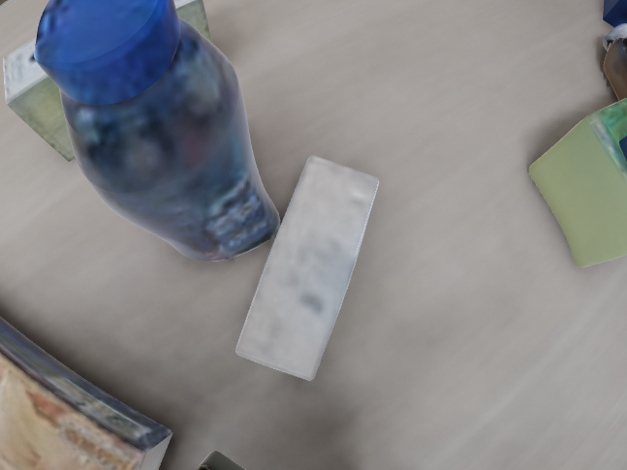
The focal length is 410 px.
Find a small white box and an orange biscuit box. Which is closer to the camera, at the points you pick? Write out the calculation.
Small white box: pixel (315, 292), depth ~ 17.8 cm
Orange biscuit box: pixel (33, 465), depth ~ 14.7 cm
Comparison: 14.7 < 17.8
Answer: orange biscuit box
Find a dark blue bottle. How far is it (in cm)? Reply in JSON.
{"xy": [181, 198], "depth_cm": 14.6}
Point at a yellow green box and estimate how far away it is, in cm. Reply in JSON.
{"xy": [590, 189], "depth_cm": 22.2}
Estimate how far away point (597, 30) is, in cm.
34.1
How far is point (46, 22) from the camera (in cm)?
8.3
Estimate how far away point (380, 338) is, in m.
0.235
